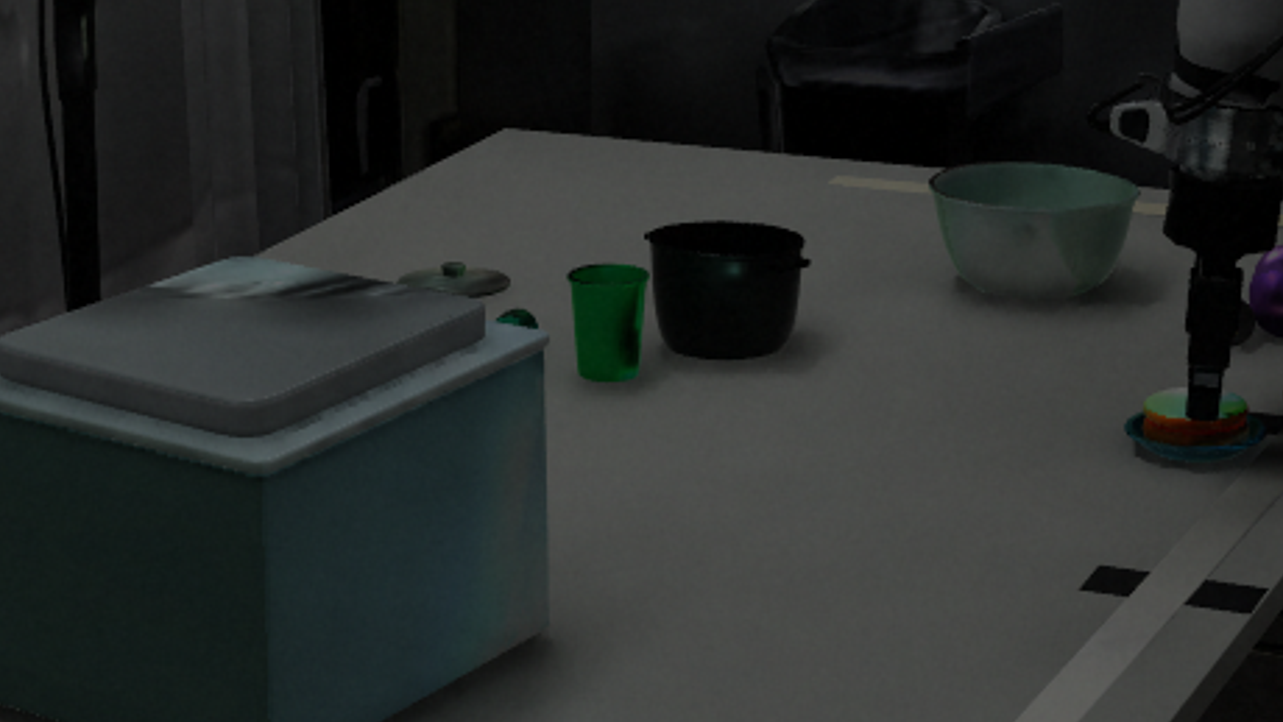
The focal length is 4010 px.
A grasp on the black pot requires a jaw opening of about 0.11 m.
From the camera's viewpoint, the closer of the mint green bowl and the pale teal box is the pale teal box.
The camera's distance to the green cup comes out to 2.94 m.
